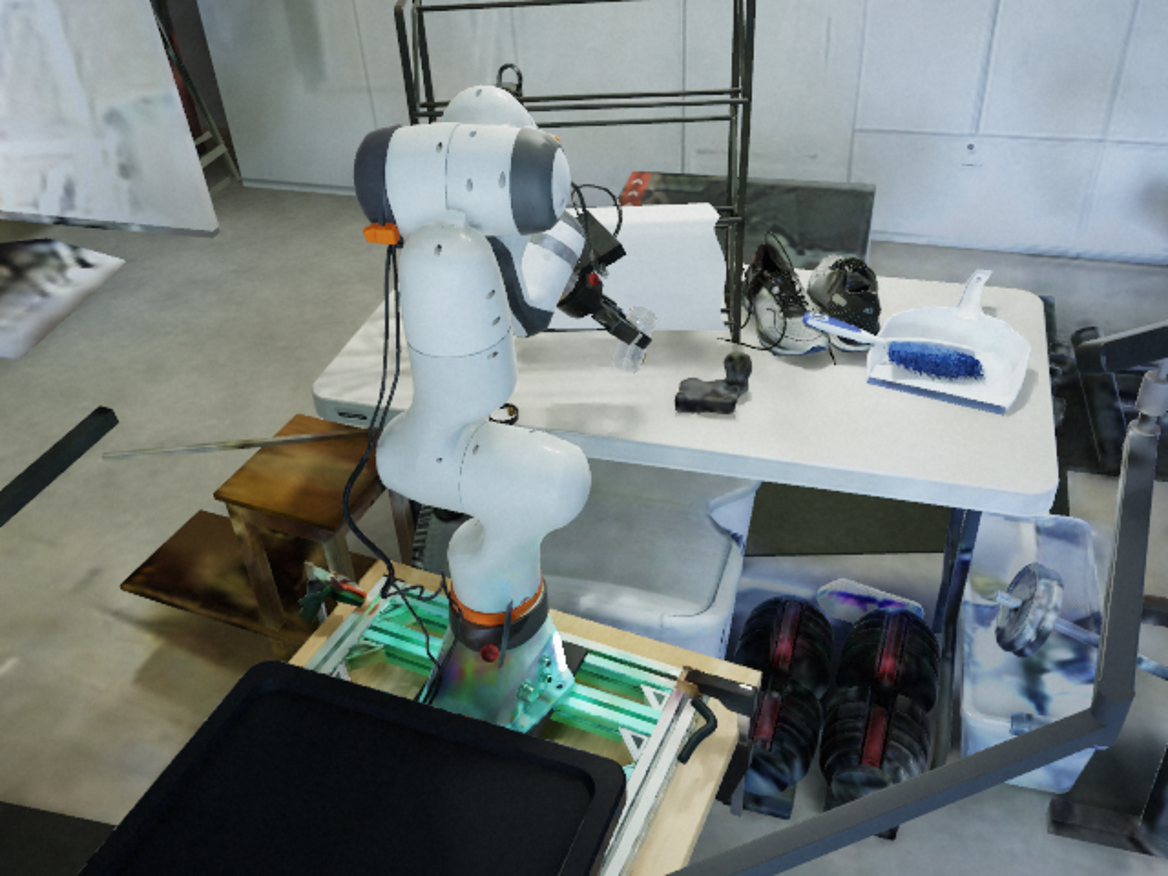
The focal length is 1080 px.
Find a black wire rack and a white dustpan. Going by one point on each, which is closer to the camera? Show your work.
Black wire rack: at (745, 35), depth: about 158.5 cm
White dustpan: at (991, 338), depth: about 184.2 cm
Depths: 158.5 < 184.2
Closer to the camera: black wire rack
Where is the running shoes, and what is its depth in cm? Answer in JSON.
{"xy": [800, 342], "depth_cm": 183.4}
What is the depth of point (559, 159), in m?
1.058
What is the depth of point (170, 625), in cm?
261.9
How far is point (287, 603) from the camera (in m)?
2.458
